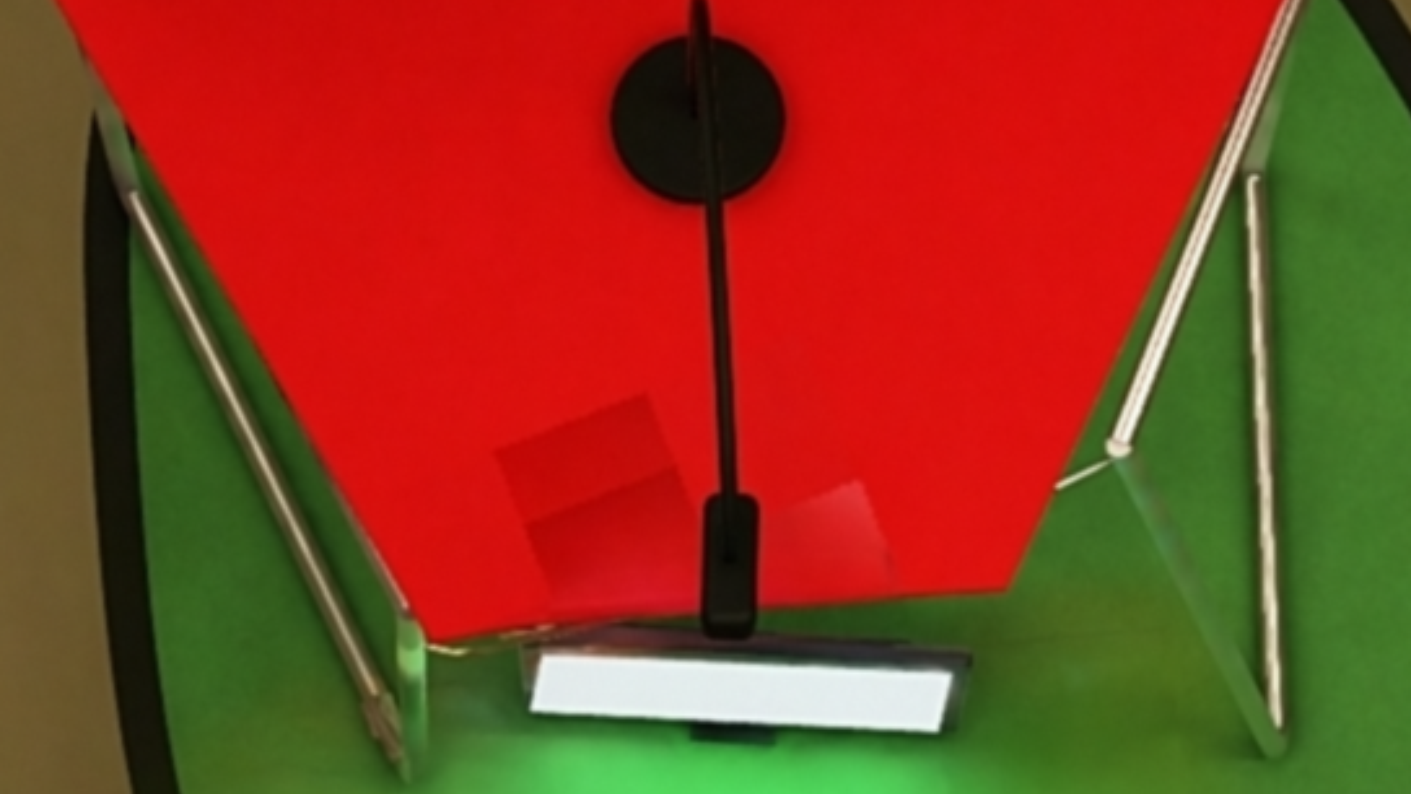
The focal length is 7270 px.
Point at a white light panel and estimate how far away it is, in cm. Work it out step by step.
Position in the image: (722, 709)
Endpoints: (521, 672), (964, 701)
Apparent size = √((964 - 521)² + (701 - 672)²) = 444 px
True size ≈ 26.8 cm
Depth = focal length · true size / apparent size = 7270 · 26.8 / 444 = 438.8 cm
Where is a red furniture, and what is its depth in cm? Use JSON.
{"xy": [574, 240], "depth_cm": 412.3}
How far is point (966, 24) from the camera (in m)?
4.178
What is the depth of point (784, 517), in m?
4.083
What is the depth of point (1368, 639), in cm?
454.8
